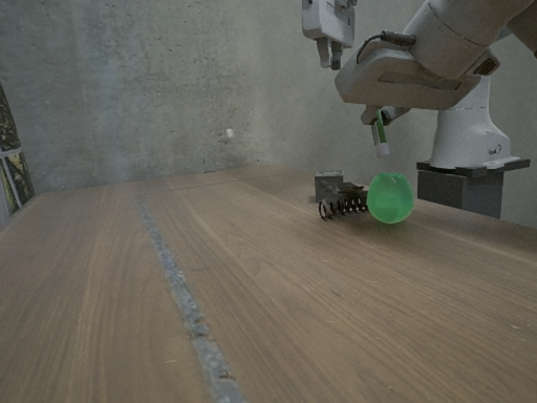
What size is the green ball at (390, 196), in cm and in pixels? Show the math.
True size ≈ 7.4 cm
Endpoints: (390, 173), (390, 223)
Size in the image = 223 - 173 = 50 px
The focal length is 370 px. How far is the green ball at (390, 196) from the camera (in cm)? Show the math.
Distance from the camera = focal length * true size / size in the image = 370 * 7.4 / 50 = 54.8 cm
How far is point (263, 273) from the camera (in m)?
0.420
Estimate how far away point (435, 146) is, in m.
0.935
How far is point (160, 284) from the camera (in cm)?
41.0
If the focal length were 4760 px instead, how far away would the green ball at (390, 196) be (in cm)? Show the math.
Distance from the camera = focal length * true size / size in the image = 4760 * 7.4 / 50 = 704.5 cm
